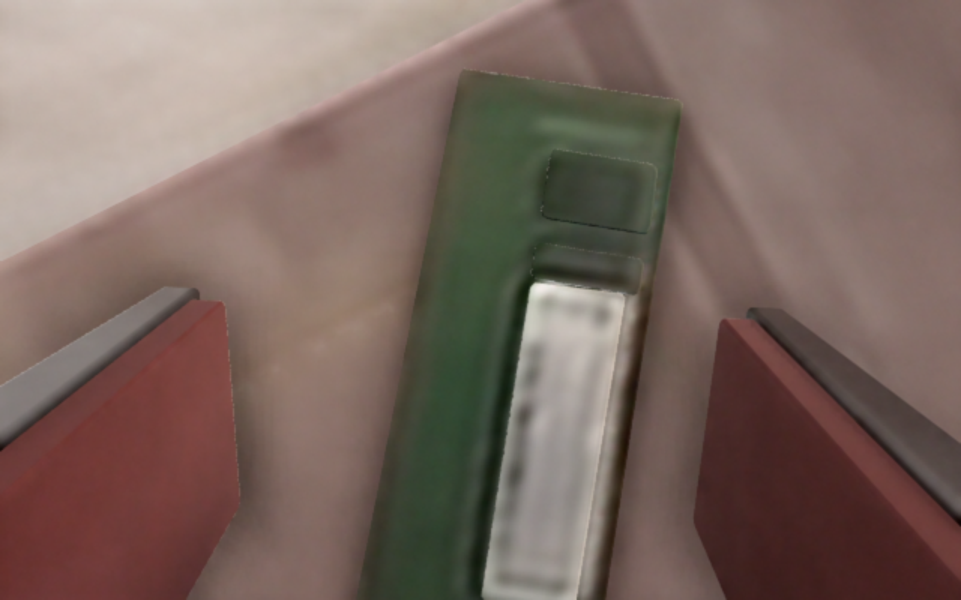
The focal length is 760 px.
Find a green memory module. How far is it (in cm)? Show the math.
Pixel: (541, 468)
Edges: (408, 332), (641, 368)
Size in pixels = sqrt((641 - 408)**2 + (368 - 332)**2) = 236 px
Real size ~ 2.9 cm
Depth = focal length * real size / size in pixels = 760 * 2.9 / 236 = 9.3 cm
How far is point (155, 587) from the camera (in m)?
0.06
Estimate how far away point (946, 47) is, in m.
0.10
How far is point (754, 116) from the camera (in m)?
0.10
